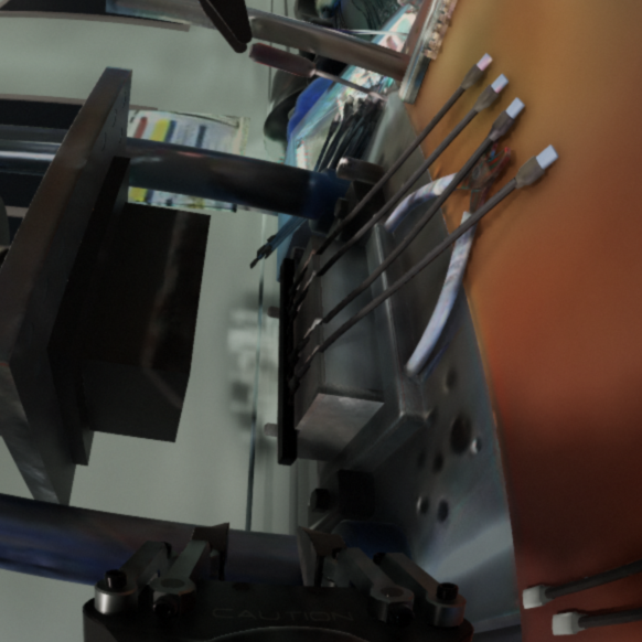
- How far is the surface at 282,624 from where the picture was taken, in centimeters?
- 10cm
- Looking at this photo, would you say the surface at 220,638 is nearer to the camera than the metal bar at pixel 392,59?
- Yes
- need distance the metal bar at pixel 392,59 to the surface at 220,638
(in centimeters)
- 42cm
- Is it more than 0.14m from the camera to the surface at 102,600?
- No
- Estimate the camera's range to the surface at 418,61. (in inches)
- 14in
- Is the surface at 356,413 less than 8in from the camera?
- No
